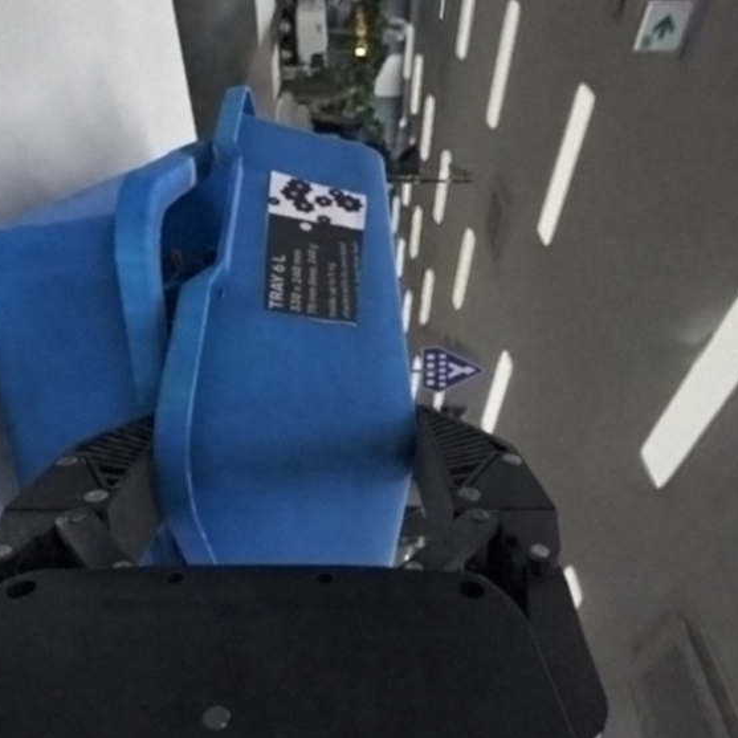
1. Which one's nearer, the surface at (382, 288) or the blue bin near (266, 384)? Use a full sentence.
Weighing the surface at (382, 288) against the blue bin near (266, 384) for camera distance, the nearer is the blue bin near (266, 384).
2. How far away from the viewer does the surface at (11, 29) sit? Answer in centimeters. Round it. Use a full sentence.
The distance from the camera to the surface at (11, 29) is 23 centimeters.
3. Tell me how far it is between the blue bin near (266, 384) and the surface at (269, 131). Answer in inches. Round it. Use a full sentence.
Measured point to point, the blue bin near (266, 384) and the surface at (269, 131) are 6 inches apart.
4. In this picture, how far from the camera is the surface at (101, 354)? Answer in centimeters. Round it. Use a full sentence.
Looking through the camera, the surface at (101, 354) is about 20 centimeters away.
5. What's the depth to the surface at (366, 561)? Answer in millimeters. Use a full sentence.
Relative to the camera, the surface at (366, 561) sits at a depth of 253 millimeters.
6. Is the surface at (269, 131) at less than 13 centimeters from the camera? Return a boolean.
false
